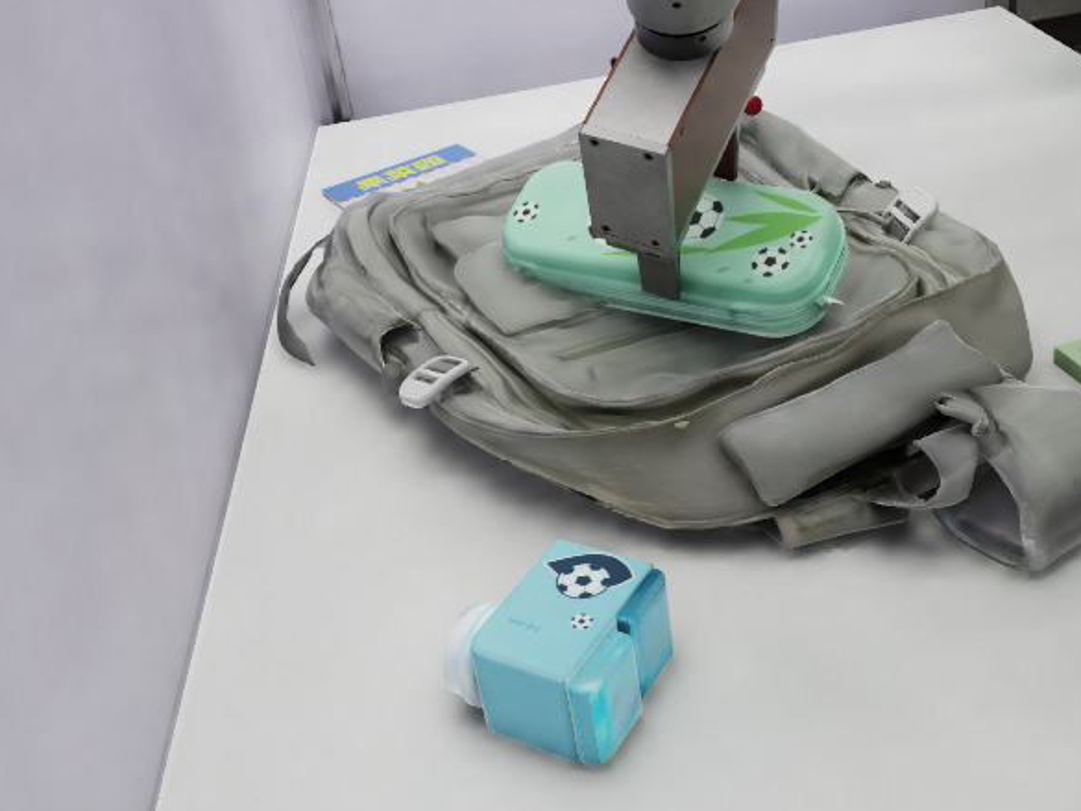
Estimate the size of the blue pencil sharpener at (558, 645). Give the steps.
Physical size: about 8.9 cm
Edge pixels: (509, 738), (608, 552)
Apparent size = sqrt((608 - 509)^2 + (738 - 552)^2) = 211 px
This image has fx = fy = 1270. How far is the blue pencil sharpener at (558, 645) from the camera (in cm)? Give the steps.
Depth = focal length * physical size / apparent size = 1270 * 8.9 / 211 = 53.6 cm
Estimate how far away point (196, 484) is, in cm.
68.0
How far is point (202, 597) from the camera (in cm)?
65.8
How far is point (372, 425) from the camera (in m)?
0.778
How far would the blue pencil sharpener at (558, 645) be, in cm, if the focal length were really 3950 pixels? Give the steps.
Depth = focal length * physical size / apparent size = 3950 * 8.9 / 211 = 166.6 cm
